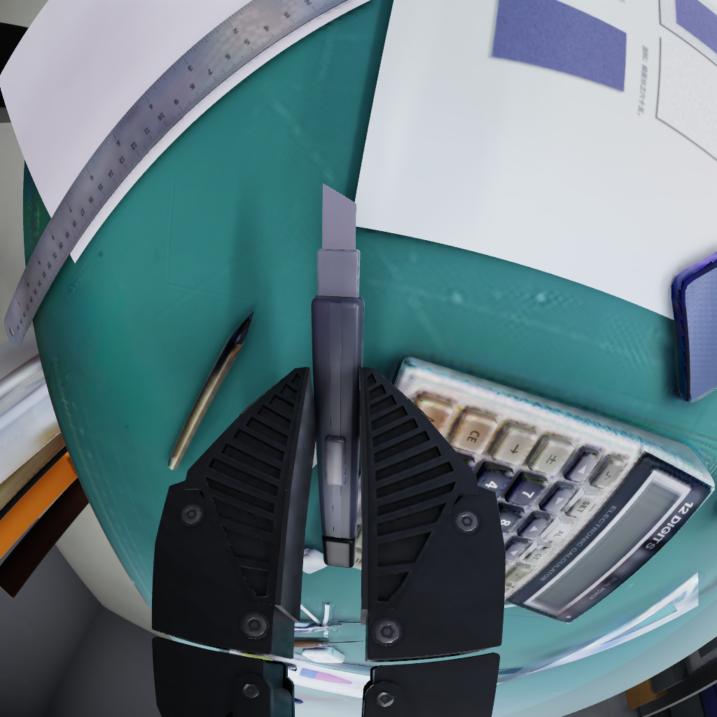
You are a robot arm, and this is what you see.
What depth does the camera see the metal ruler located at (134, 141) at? Around 12.0 cm
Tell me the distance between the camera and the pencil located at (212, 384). Around 16.7 cm
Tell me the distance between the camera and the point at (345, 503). Around 12.7 cm
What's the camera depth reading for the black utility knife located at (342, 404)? Around 10.8 cm
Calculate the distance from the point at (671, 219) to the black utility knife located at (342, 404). Around 16.5 cm
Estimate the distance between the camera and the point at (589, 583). Around 16.7 cm
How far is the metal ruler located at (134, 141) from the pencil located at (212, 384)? Around 12.7 cm
